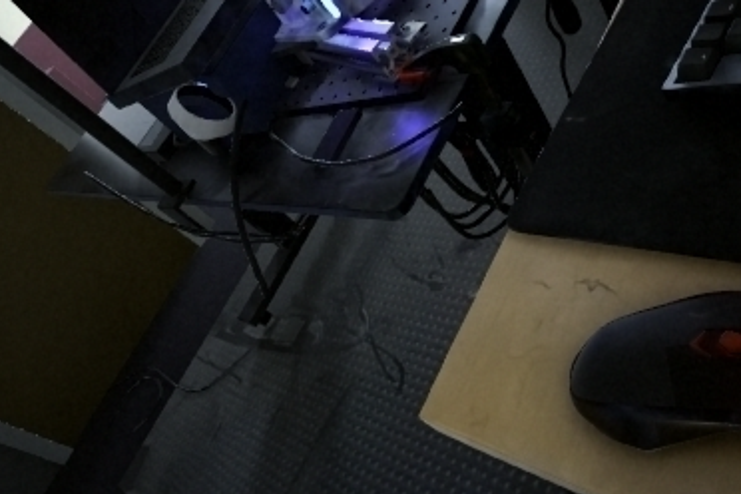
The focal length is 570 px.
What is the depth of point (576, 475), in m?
0.28
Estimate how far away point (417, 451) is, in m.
1.24
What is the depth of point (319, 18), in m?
0.69
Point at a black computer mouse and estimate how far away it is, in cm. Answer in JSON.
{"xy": [698, 347], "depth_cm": 24.4}
